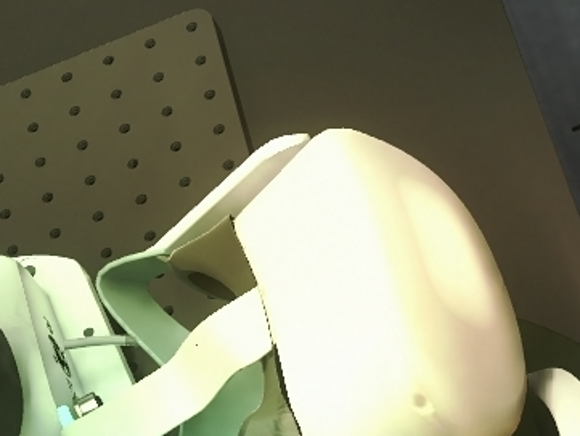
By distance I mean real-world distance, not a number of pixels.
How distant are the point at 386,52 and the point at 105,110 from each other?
0.16m

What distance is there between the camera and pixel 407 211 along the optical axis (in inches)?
46.50

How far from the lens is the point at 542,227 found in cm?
142.0

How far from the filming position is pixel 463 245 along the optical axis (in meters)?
1.20

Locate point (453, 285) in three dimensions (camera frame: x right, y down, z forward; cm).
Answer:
(6.9, 2.8, 117.0)

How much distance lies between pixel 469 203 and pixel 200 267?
24.3cm

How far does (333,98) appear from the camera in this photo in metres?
1.51

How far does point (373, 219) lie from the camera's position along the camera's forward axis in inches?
45.97

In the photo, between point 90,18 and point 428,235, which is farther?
point 90,18

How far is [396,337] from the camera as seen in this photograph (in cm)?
113.8

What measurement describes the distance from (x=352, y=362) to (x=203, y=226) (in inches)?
6.13

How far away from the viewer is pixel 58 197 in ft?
4.98

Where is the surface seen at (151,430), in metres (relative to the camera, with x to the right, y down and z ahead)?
(-0.062, 0.095, 1.247)

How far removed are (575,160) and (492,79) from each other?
100.9 cm

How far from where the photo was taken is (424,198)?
120.3cm

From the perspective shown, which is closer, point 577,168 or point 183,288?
point 183,288

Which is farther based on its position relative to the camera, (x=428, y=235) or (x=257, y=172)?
(x=257, y=172)

